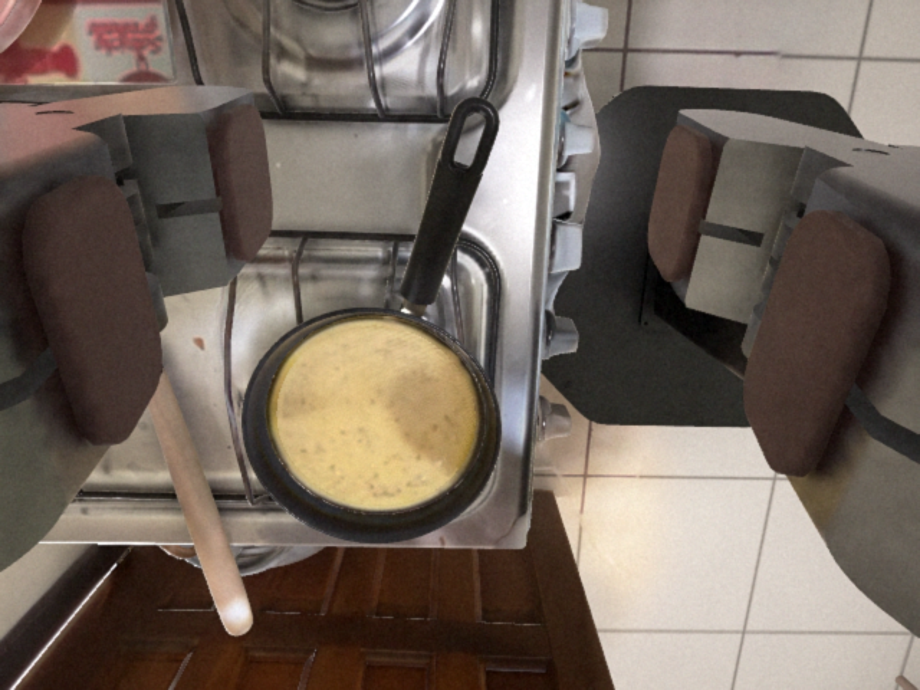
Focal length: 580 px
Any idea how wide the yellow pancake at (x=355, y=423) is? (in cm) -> The yellow pancake at (x=355, y=423): about 12.2 cm.
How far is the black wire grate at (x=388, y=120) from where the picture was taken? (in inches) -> The camera is 12.5 in from the black wire grate at (x=388, y=120).
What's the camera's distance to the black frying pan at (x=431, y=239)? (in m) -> It's roughly 0.253 m from the lens.
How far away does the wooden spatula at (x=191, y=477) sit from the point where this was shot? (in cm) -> Maybe 36.6 cm.
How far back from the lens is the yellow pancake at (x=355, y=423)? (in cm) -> Around 32.4 cm.
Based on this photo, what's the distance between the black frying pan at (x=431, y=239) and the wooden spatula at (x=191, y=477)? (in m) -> Roughly 0.234 m.
